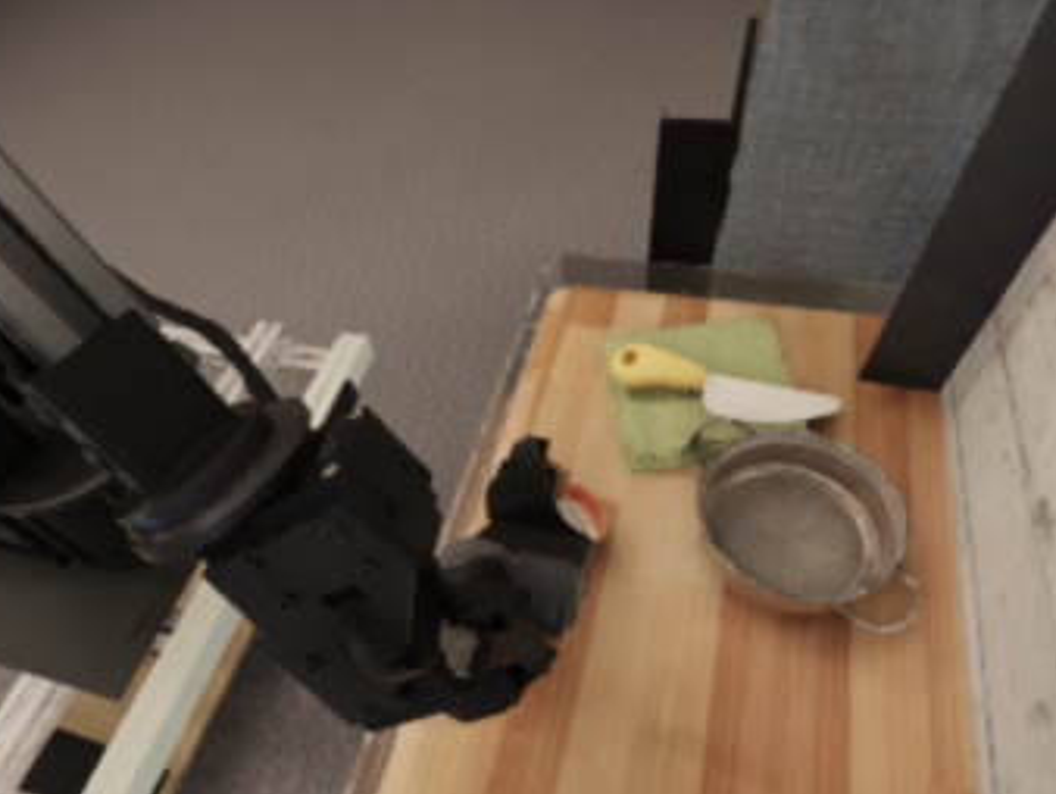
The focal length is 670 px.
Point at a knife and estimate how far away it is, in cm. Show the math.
Pixel: (798, 407)
Edges: (609, 360), (817, 418)
Size in the image = sqrt((817 - 609)**2 + (418 - 360)**2) = 216 px
Actual size ~ 12.4 cm
Depth = focal length * actual size / size in the image = 670 * 12.4 / 216 = 38.5 cm
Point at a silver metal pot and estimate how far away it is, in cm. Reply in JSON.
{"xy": [801, 517], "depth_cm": 35.9}
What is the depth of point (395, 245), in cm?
150.9
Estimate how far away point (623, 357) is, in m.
0.41
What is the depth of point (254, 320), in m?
1.41
